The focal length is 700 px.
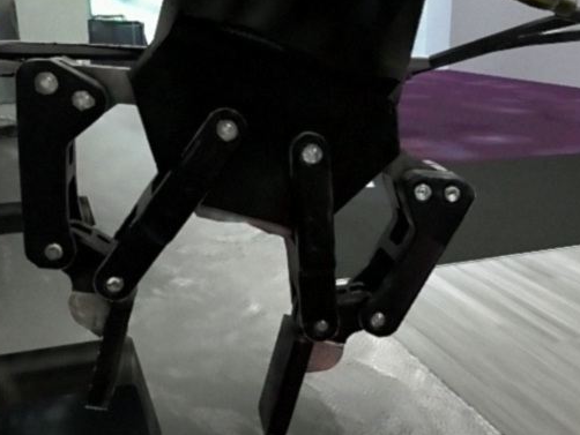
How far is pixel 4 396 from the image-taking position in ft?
1.664

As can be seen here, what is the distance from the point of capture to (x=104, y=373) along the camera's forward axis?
224 mm

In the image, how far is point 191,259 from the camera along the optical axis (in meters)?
0.689

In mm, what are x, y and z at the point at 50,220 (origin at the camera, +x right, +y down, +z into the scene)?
(-68, 1, 206)

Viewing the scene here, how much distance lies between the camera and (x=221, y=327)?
536 mm

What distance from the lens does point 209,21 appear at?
0.188 m

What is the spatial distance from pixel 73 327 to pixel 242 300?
0.133 m

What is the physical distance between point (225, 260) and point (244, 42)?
507mm

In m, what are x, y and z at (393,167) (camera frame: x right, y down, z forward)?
(0.034, -0.016, 0.228)

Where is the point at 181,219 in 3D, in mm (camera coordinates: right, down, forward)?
(-31, 1, 208)

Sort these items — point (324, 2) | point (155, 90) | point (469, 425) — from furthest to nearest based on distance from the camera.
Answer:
point (469, 425) → point (155, 90) → point (324, 2)

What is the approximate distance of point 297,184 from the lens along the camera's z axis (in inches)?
8.29

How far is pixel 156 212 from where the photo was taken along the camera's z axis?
0.206 m

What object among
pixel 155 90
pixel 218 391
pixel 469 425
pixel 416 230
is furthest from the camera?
pixel 218 391

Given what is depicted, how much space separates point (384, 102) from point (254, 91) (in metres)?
0.039

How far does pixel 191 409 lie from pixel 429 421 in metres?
0.142

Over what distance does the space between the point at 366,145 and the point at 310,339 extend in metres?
0.067

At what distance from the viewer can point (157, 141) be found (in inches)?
8.24

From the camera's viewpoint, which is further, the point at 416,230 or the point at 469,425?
the point at 469,425

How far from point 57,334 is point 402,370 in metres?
0.256

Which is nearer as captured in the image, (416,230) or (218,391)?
(416,230)

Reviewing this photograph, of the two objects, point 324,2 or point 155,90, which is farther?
point 155,90

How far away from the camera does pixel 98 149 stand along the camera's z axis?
49.41 inches
